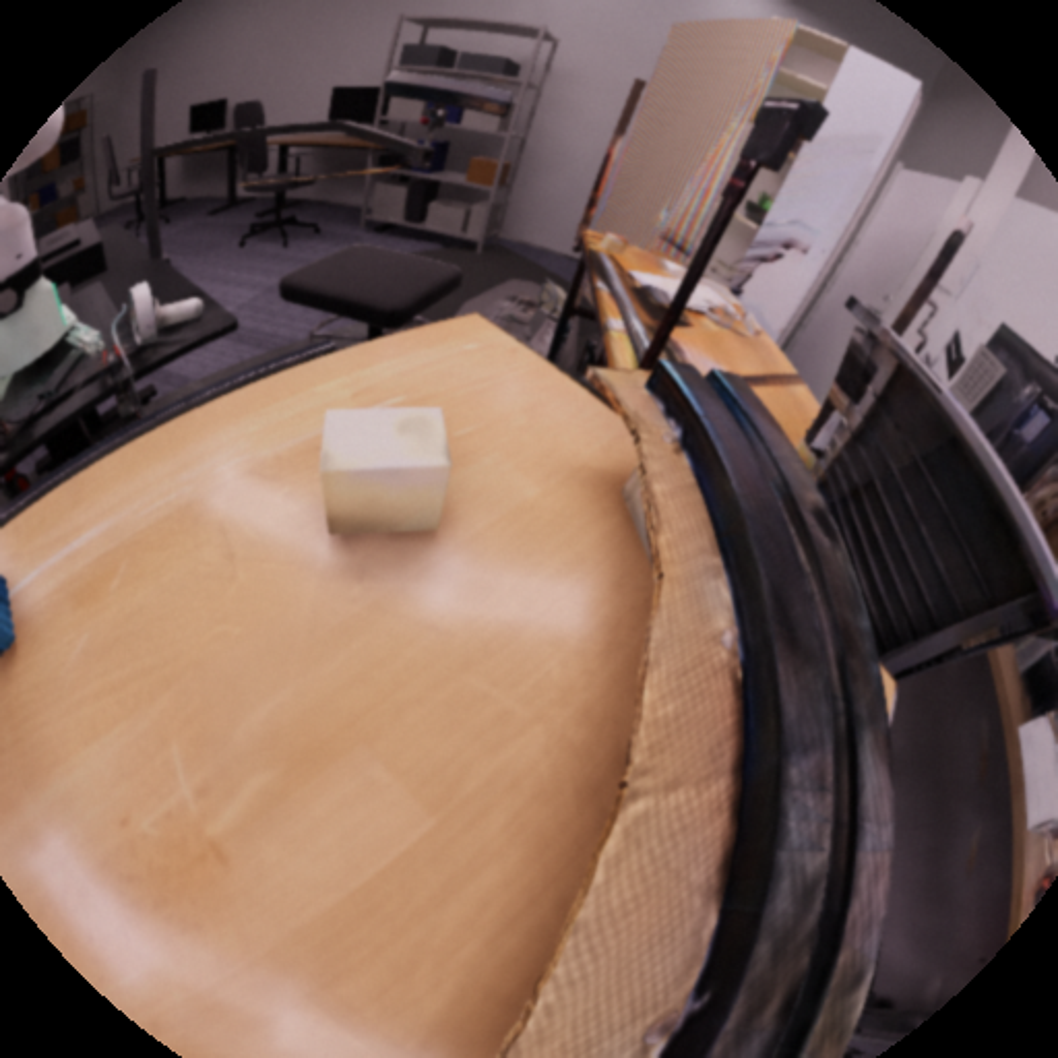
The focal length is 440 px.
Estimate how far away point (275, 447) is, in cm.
20.9
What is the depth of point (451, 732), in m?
0.153
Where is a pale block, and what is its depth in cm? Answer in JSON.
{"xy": [403, 461], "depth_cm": 16.6}
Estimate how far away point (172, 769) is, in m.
0.108
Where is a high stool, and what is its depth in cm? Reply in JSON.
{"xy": [370, 271], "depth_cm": 110.5}
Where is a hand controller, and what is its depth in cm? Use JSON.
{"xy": [143, 325], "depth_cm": 37.2}
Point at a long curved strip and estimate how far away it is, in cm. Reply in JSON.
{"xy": [775, 718], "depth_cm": 10.9}
